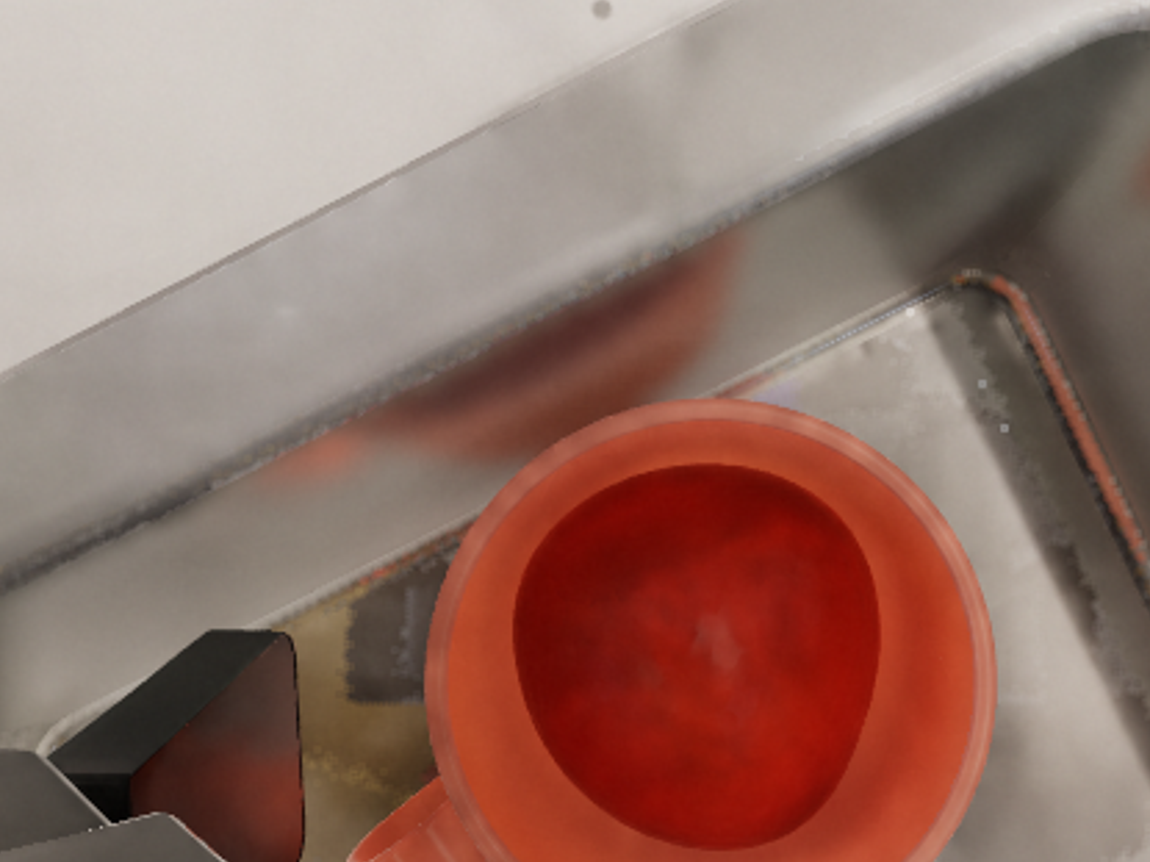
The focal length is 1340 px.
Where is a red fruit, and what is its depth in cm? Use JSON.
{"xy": [768, 638], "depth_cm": 13.1}
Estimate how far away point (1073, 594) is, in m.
0.173
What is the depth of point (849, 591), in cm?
14.0
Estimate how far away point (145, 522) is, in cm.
10.6
